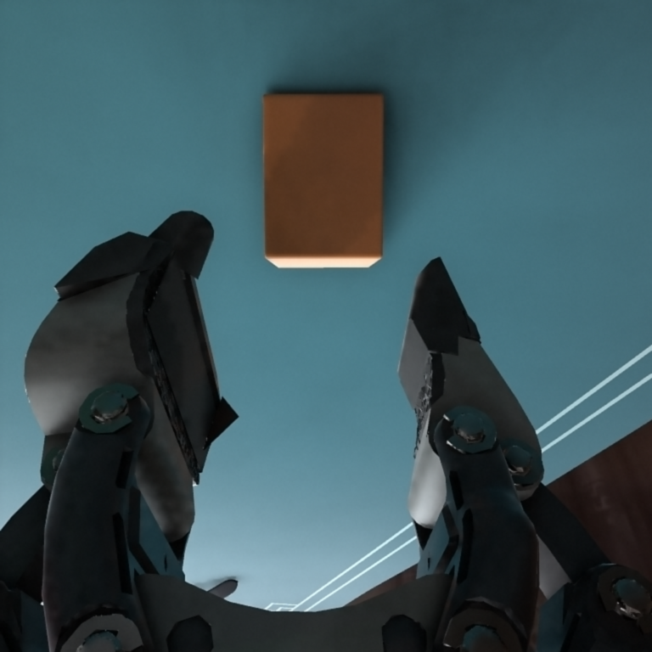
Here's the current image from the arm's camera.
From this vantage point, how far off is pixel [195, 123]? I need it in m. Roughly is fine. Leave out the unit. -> 0.14
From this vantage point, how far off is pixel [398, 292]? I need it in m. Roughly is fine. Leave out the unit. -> 0.19
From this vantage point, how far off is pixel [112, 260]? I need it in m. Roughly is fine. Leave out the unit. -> 0.09
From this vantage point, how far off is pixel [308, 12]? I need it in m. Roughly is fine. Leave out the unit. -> 0.12
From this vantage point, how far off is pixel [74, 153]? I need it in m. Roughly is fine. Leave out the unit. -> 0.14
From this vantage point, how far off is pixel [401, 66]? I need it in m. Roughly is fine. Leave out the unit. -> 0.13
